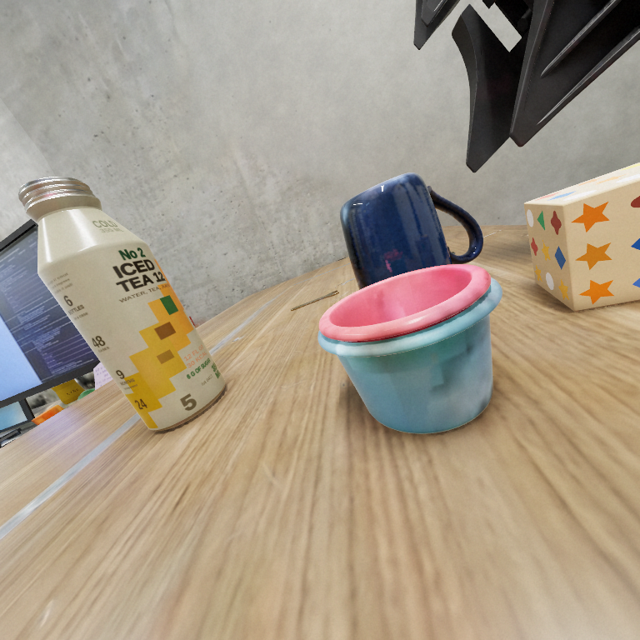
Q1. Please estimate how far the dark blue cup at (381, 216) lies from the point at (180, 563).
A1. About 21.3 centimetres, straight-line.

Q2. camera to the dark blue cup at (381, 216) distance pls
A2. About 18.7 centimetres.

Q3. Need to know if the point at (526, 516) is further from the camera than the bottle at (142, 300). Answer yes or no.
A3. No

Q4. Hey, which is nearer the camera, the point at (274, 362) or the point at (180, 563)?
A4. The point at (180, 563) is the nearer one.

Q5. Find the depth of the point at (498, 347).
A5. I'd say 13.1 centimetres.

